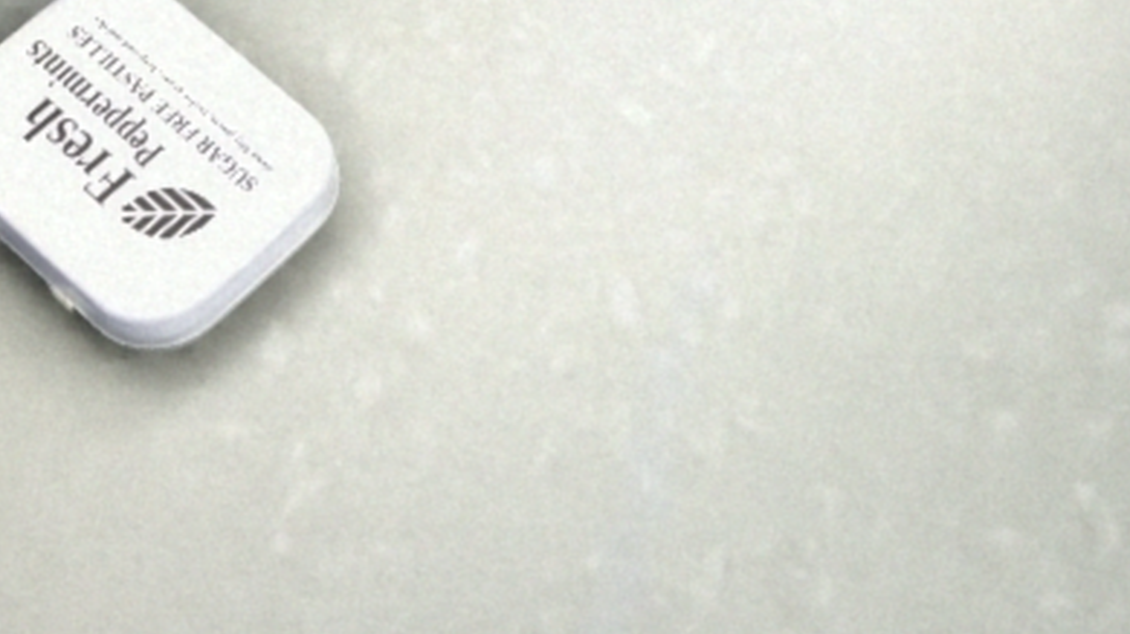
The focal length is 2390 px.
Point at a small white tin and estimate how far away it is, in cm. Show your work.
Location: (114, 123)
Edge pixels: (11, 37), (260, 286)
Size in pixels = √((260 - 11)² + (286 - 37)²) = 352 px
Real size ≈ 6.0 cm
Depth = focal length × real size / size in pixels = 2390 × 6.0 / 352 = 40.7 cm
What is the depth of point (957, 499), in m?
0.37
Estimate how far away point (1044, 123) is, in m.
0.41
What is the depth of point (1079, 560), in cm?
36.6
